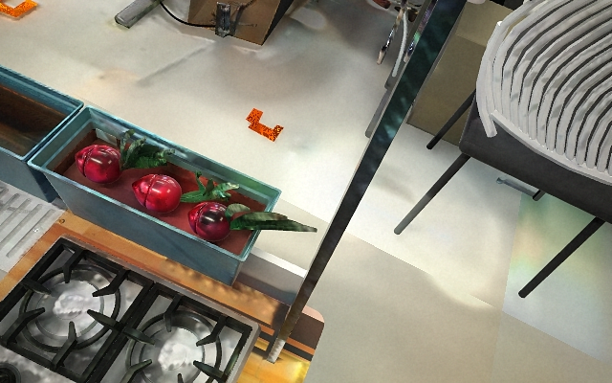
The camera's distance to the white sink near (58, 204) comes out to 64 cm.
By my estimate, the toy radish near (149, 188) is 49 cm from the camera.
Seen from the camera, the stove near (148, 293) lies at a depth of 57 cm.
Pixel (67, 333) sits 53 cm from the camera.
The distance from the camera to pixel (410, 342) is 123 cm.
The direct distance between the white sink near (58, 204) and the toy radish near (149, 188) works out to 23 cm.
The distance from the camera to pixel (301, 17) is 203 cm.
